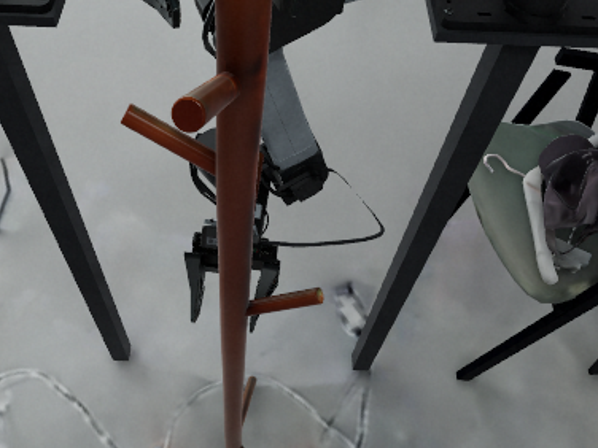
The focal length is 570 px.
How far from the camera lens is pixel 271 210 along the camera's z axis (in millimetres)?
1752

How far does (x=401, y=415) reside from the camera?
1.40 meters

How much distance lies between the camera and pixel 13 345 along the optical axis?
4.615 ft

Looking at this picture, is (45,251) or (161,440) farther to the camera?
(45,251)

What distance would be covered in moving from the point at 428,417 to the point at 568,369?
1.345ft

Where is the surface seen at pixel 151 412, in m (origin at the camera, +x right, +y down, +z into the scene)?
(-0.366, 0.468, 1.341)

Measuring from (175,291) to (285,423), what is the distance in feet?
1.56

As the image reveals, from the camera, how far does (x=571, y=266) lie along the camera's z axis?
1.15m

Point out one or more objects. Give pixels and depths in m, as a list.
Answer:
- white clothes hanger [535,213]: 1.207 m
- brown wooden coat rack [234,173]: 0.434 m
- grey cap [570,175]: 1.204 m

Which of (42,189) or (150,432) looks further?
(150,432)

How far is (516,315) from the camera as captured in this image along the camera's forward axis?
1611 mm

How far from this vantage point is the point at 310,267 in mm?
1641

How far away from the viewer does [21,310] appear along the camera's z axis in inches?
57.82

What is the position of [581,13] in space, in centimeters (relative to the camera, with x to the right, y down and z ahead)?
(29.8, -22.2, 66.1)

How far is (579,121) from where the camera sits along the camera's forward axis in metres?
1.41

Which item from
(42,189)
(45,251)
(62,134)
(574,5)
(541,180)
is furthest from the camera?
(62,134)

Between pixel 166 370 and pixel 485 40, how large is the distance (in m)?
1.09

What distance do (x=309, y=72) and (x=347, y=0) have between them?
1665mm
